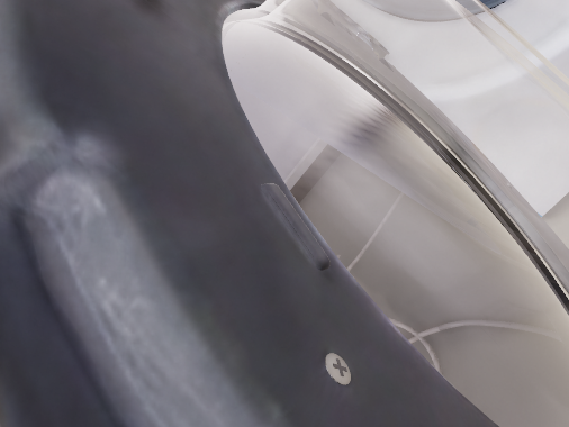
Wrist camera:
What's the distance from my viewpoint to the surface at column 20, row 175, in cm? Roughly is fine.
The depth is 10 centimeters.
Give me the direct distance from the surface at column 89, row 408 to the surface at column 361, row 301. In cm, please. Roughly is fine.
My estimate is 7 centimeters.
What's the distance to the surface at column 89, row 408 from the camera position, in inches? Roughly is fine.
About 3 inches from the camera.
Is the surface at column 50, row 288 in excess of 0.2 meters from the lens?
Nope.
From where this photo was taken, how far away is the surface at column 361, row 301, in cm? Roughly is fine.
That's 13 centimeters.
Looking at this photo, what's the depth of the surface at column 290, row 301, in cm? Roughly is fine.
Roughly 11 centimeters.
